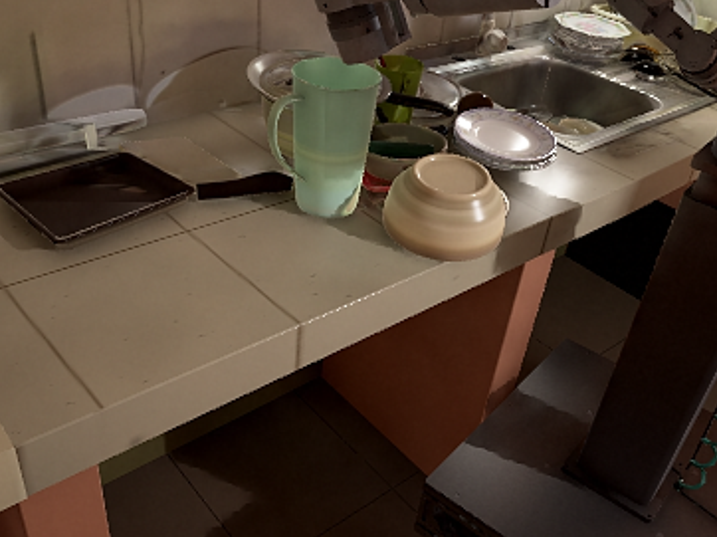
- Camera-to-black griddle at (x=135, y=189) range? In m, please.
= 1.14
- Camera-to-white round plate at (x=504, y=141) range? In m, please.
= 1.37
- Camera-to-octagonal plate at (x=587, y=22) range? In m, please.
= 1.96
